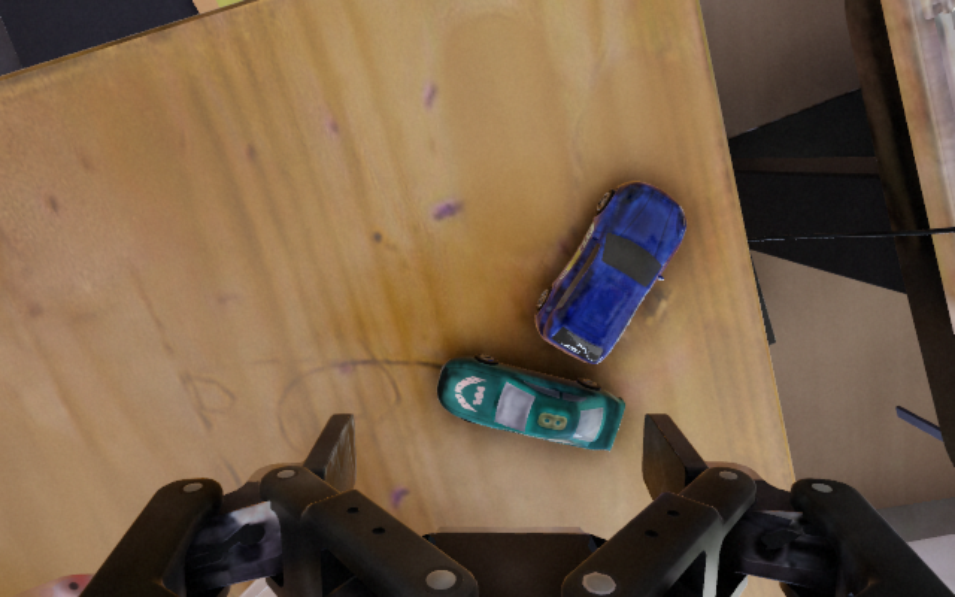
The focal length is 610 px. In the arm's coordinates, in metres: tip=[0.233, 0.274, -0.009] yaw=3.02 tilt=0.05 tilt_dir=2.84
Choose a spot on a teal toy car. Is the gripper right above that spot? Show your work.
Teal toy car: at (466, 391)
Going straight down, the gripper lands at: (491, 395)
Offset right in the image ≈ -0.009 m
Offset up in the image ≈ 0.002 m
Image right, in the arm's axes = (cos(yaw), sin(yaw)) = (cos(3.02), sin(3.02)) = (-0.993, 0.121)
Image up, in the arm's axes = (-sin(yaw), cos(yaw)) = (-0.121, -0.993)
Move = offset right × image right + offset up × image up = -0.009 × (-0.993, 0.121) + 0.002 × (-0.121, -0.993) = (0.009, -0.003) m
New position = tip + move = (0.233, 0.274) + (0.009, -0.003) = (0.242, 0.271) m
Length of the move = √(0.009² + (-0.003)²) = 0.009 m
Lined up (within 0.02 m)? 0.009 < 0.02, so yes
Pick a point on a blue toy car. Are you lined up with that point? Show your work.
Blue toy car: at (606, 260)
Going straight down, the gripper lands at: (491, 395)
Offset right in the image ≈ 0.039 m
Offset up in the image ≈ 0.052 m
Image right, in the arm's axes = (cos(yaw), sin(yaw)) = (cos(3.02), sin(3.02)) = (-0.993, 0.121)
Image up, in the arm's axes = (-sin(yaw), cos(yaw)) = (-0.121, -0.993)
Move = offset right × image right + offset up × image up = 0.039 × (-0.993, 0.121) + 0.052 × (-0.121, -0.993) = (-0.045, -0.047) m
New position = tip + move = (0.233, 0.274) + (-0.045, -0.047) = (0.188, 0.227) m
Length of the move = √((-0.045)² + (-0.047)²) = 0.065 m
Lined up (within 0.02 m)? 0.065 ≥ 0.02, so no
